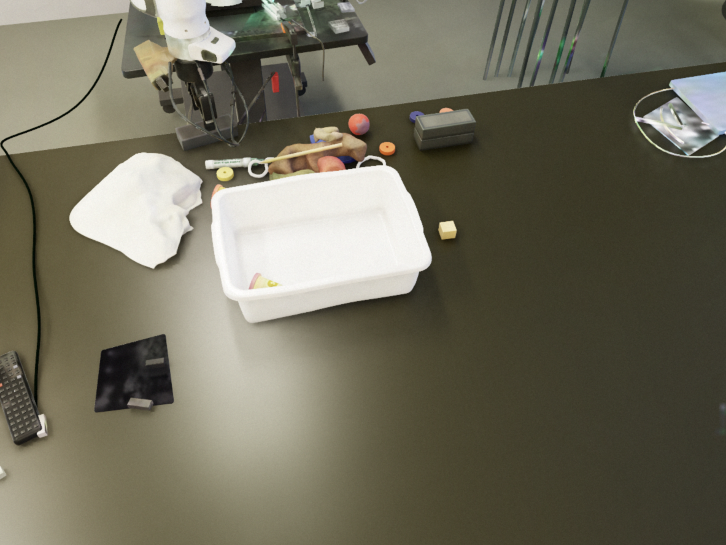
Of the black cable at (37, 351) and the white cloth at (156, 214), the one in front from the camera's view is the black cable.
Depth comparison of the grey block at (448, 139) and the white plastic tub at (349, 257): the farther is the grey block.
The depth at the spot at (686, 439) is 1002 millimeters.
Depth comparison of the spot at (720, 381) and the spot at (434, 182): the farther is the spot at (434, 182).
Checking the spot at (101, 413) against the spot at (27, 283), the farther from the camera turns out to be the spot at (27, 283).
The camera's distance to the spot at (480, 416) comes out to 1017 millimeters.
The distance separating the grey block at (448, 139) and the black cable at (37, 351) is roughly 926 millimeters.
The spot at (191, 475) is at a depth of 946 millimeters.
